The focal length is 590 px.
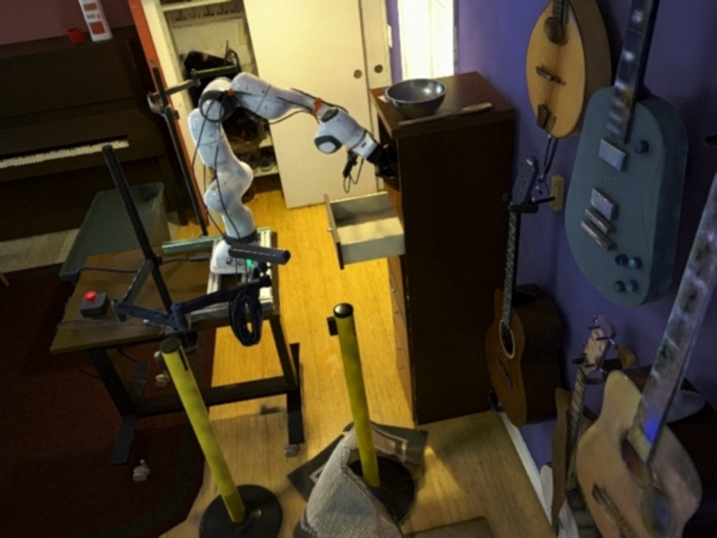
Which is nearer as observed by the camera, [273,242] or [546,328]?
[546,328]

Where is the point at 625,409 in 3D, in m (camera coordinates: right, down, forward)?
(0.523, 0.276, 1.157)

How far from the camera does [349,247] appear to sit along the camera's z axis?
6.928 feet

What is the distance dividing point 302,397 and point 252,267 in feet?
3.02

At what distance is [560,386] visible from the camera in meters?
1.88

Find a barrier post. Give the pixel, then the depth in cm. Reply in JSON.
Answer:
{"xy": [399, 475], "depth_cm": 249.9}

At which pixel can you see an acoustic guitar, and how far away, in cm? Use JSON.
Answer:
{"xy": [530, 384], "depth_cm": 187.4}

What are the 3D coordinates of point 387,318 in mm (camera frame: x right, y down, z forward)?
(167, 279, 3356)

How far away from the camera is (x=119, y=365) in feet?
8.65

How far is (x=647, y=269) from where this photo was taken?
3.572 ft

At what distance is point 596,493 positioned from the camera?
131.5 centimetres

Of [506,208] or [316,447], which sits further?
[316,447]

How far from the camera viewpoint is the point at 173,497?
2.58 meters

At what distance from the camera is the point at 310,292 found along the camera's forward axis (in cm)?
361.6

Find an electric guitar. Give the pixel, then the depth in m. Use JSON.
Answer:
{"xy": [623, 228], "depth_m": 1.127}

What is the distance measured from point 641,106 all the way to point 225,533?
85.16 inches

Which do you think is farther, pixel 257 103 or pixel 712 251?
pixel 257 103

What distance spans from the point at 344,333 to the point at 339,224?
0.59 m

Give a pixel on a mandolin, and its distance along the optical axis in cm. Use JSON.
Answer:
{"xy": [558, 56], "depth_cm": 136.1}

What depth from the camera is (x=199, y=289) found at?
235.4cm

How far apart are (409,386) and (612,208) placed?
5.474 feet
